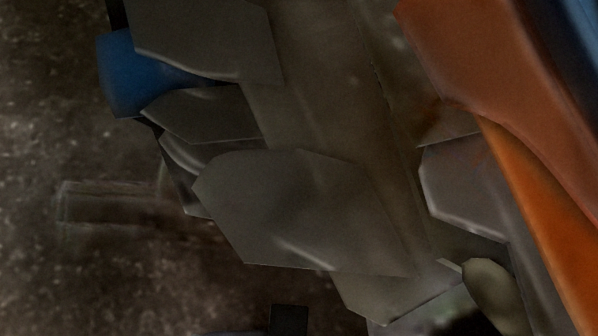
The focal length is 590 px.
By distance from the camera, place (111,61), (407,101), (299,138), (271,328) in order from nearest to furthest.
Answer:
(407,101) → (299,138) → (111,61) → (271,328)

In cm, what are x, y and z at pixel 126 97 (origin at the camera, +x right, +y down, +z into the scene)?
(-10.4, -4.3, 35.3)

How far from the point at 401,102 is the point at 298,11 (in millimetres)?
88

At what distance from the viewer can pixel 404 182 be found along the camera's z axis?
12.90 inches

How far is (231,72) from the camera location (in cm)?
33.2

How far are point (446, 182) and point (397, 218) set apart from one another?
3.4 cm

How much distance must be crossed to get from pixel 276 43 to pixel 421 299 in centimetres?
16.5

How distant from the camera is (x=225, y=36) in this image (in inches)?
13.21

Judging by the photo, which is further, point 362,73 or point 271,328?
point 271,328

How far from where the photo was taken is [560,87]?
7.98 inches

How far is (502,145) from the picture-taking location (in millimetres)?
201

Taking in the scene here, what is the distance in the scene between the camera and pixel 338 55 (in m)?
0.34

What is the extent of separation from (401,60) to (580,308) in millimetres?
165

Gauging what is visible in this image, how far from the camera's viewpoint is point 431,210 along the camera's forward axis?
30.4 cm

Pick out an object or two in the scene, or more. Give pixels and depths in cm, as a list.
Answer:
- orange plate (472, 42): 20.3 cm
- dark grey offcut (331, 212): 31.9 cm
- dark grey metal sheet (232, 113): 35.7 cm

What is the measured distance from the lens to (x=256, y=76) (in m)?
0.33

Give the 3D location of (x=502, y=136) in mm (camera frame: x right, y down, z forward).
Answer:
(70, -11, 202)

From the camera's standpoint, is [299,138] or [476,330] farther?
[476,330]
